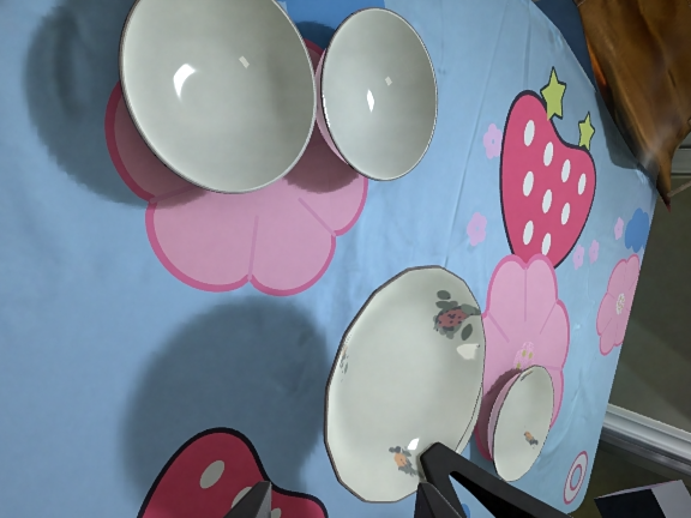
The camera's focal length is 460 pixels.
the spot at column 350, row 372 distance from the white bowl located at column 254, row 121 - 132 mm.
the white bowl located at column 254, row 121 distance from lens - 230 mm.
farther of the spot at column 606, row 66 and the spot at column 394, row 483 - The spot at column 606, row 66.
distant one of the spot at column 415, row 91, the spot at column 350, row 372 - The spot at column 415, row 91.
viewer distance to the spot at column 370, row 477 - 217 mm.
3D distance between the spot at column 208, row 24 and the spot at column 394, row 483 - 233 mm.
the spot at column 184, row 154 distance from lens - 205 mm.
